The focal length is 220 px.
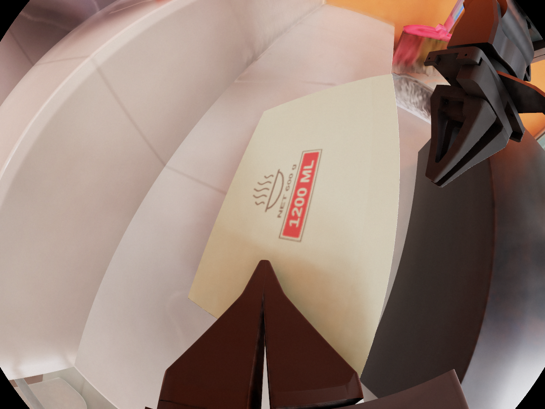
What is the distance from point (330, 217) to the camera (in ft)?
0.35

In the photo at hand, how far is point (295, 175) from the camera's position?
0.13 meters

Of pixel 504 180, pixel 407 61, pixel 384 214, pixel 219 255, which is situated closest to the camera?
pixel 384 214

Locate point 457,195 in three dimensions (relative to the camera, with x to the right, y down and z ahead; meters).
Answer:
(0.262, -0.013, 0.233)

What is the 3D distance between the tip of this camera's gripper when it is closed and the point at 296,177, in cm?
5.7

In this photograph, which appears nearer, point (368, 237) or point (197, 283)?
point (368, 237)

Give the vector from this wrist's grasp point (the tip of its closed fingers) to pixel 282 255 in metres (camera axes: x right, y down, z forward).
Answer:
(0.009, -0.006, 0.005)

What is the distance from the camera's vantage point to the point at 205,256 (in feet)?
0.49

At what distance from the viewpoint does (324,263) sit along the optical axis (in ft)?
0.33

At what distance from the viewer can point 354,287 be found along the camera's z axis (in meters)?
0.09

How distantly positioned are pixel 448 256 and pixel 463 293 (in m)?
0.06

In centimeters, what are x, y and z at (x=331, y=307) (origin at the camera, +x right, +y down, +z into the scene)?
(2.6, 4.6, 8.8)

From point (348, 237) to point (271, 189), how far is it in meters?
0.06

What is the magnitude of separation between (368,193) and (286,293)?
0.06 m

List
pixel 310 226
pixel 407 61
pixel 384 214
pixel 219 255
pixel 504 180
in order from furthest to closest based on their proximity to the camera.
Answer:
pixel 407 61, pixel 504 180, pixel 219 255, pixel 310 226, pixel 384 214

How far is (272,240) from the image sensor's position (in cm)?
12.2

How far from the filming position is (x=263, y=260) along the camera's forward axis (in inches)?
4.07

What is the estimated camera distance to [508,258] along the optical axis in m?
0.13

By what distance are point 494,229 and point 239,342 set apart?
0.848ft

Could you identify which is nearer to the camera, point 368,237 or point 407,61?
point 368,237

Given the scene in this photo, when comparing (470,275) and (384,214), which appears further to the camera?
(470,275)

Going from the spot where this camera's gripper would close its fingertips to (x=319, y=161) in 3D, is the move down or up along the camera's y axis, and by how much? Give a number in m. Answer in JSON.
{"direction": "up", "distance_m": 0.058}

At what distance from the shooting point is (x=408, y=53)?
1.509ft

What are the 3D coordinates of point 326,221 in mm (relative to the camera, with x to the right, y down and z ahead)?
(27, 8, 108)

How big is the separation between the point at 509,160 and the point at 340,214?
32.6 centimetres

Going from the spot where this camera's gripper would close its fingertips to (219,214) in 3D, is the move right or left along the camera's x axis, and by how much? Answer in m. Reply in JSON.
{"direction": "left", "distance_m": 0.037}

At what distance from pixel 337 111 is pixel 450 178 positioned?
0.11 m
